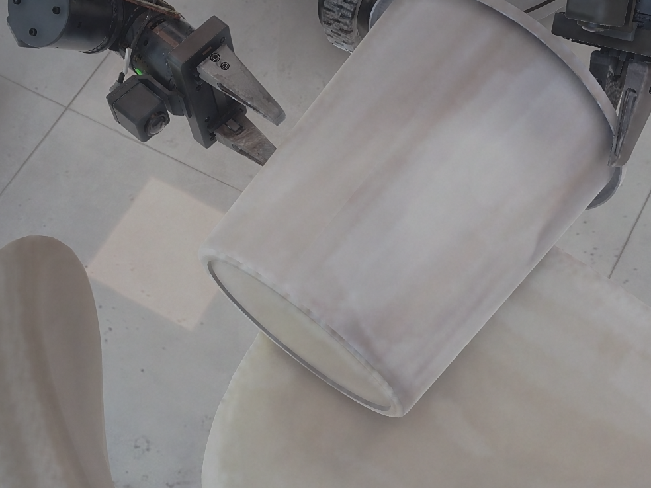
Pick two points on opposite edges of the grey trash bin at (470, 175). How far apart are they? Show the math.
True size ≈ 29.3 cm
Edges: (289, 354), (549, 30)
Size in the image = √((549 - 289)² + (354 - 30)²) = 415 px
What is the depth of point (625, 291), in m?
0.782
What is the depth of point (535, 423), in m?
0.723
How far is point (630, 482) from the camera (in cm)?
70.7
